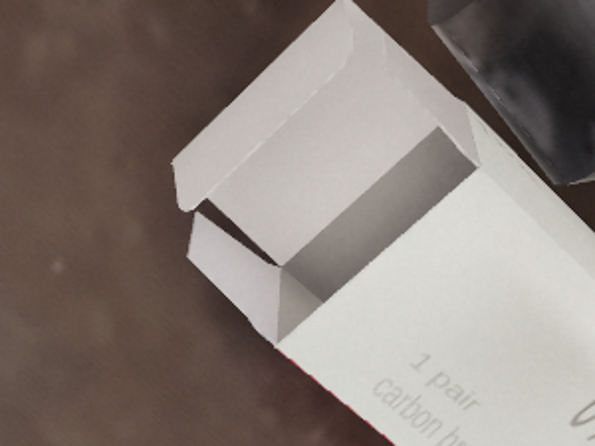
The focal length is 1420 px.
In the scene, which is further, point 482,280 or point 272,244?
point 272,244

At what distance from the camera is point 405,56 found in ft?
0.482

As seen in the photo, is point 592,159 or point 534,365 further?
point 534,365

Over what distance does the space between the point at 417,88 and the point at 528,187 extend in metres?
0.018

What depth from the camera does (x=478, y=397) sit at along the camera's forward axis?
149 mm

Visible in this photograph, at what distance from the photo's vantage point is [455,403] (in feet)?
0.492

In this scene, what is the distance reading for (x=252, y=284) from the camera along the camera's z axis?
0.508 feet

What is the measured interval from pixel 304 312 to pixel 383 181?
1.7 cm

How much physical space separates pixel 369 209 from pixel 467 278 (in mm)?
21

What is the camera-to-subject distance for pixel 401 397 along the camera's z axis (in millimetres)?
150

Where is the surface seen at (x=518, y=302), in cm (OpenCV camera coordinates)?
(2.3, 0.8, 14.4)

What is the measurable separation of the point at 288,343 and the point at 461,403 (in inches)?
0.77

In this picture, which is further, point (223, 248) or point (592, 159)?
point (223, 248)

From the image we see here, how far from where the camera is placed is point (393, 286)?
0.144 metres

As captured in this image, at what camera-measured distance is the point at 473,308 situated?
0.144 m

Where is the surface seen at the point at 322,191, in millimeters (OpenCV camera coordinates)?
(3, -4, 159)

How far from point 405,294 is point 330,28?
0.028 meters

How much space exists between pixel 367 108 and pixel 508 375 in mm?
33

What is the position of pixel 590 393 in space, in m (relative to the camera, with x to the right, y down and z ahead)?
(0.031, 0.018, 0.148)

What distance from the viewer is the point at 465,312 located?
145 millimetres

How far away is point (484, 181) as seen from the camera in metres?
0.138
